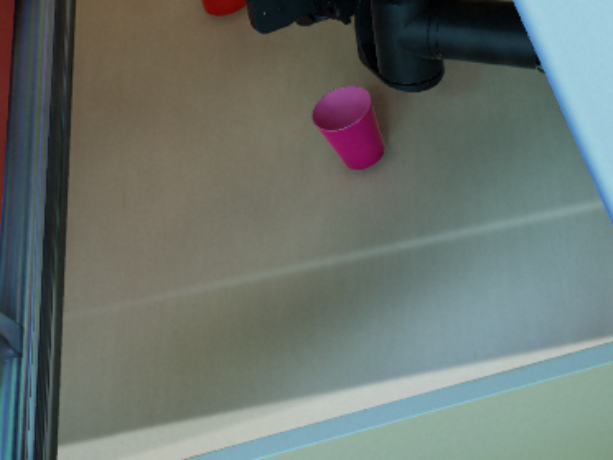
**Question:** check: width of the pink plastic cup at (364, 142) < 10 cm?
**Answer:** yep

**Question:** If you measured the pink plastic cup at (364, 142) with a tape, what would you get along its longest side? Use cm.
**Answer:** 10 cm

**Question:** what is distance of the pink plastic cup at (364, 142) to the camera
Use cm.
**Answer:** 409 cm

